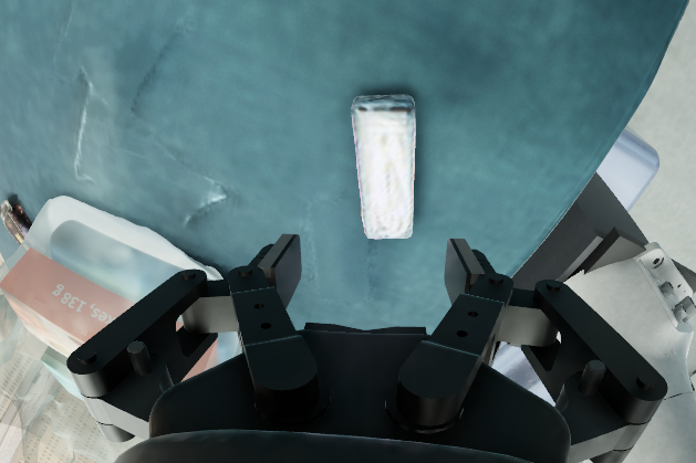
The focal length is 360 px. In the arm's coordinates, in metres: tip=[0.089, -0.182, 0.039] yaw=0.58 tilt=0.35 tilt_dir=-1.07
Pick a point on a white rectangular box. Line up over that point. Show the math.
White rectangular box: pixel (387, 158)
Spot straight below the gripper: (381, 163)
Offset right in the picture ≈ 0.004 m
Offset up in the picture ≈ 0.004 m
Picture right, in the arm's axes = (cos(yaw), sin(yaw)) = (cos(0.58), sin(0.58)) = (0.836, 0.548)
Picture up, in the arm's axes = (-sin(yaw), cos(yaw)) = (-0.548, 0.836)
Move = offset right * picture right + offset up * picture up = 0.004 * (0.836, 0.548) + 0.004 * (-0.548, 0.836) = (0.001, 0.006) m
Goal = tip + move = (0.089, -0.182) + (0.001, 0.006) = (0.090, -0.176) m
Length of the move = sqrt(0.001^2 + 0.006^2) = 0.006 m
Lined up before moving (within 0.02 m)? 0.006 < 0.02, so yes
